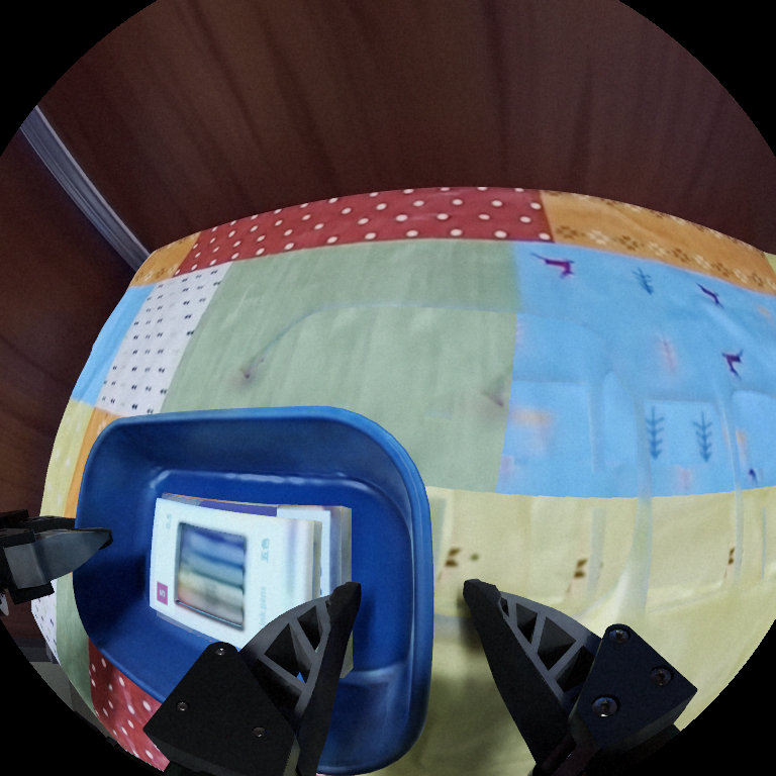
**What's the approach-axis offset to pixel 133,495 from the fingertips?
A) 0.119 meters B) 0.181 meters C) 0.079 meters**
C)

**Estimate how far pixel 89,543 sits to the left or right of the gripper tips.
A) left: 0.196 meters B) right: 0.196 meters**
A)

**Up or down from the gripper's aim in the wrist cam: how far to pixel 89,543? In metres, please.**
down: 0.013 meters

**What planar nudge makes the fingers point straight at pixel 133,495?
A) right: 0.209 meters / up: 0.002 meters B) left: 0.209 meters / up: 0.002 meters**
B)

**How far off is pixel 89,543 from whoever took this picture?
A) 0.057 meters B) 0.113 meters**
B)

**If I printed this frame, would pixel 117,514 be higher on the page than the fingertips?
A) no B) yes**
B)

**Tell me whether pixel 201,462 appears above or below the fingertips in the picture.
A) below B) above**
B)

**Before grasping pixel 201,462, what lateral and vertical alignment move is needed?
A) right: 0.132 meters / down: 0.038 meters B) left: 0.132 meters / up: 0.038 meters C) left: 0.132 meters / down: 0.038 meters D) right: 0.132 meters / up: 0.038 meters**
B)

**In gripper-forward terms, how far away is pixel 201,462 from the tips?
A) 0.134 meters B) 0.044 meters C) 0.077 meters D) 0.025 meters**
C)

